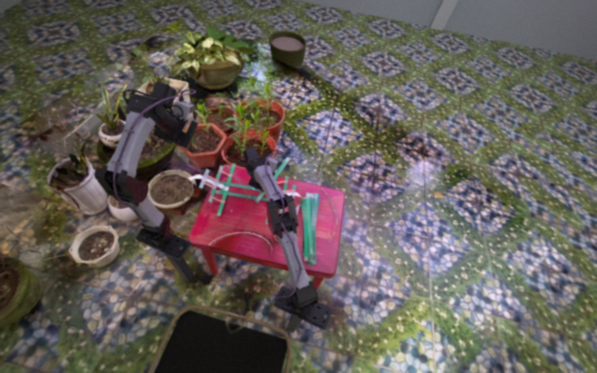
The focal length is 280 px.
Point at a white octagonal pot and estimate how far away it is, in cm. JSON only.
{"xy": [102, 239], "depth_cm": 153.5}
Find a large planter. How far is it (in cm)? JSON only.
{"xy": [211, 59], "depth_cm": 201.8}
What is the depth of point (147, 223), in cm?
99.7
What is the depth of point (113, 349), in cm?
134.8
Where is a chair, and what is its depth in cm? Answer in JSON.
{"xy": [183, 352], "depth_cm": 108.9}
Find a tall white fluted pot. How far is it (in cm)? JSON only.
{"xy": [62, 178], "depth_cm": 151.5}
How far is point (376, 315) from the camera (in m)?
1.567
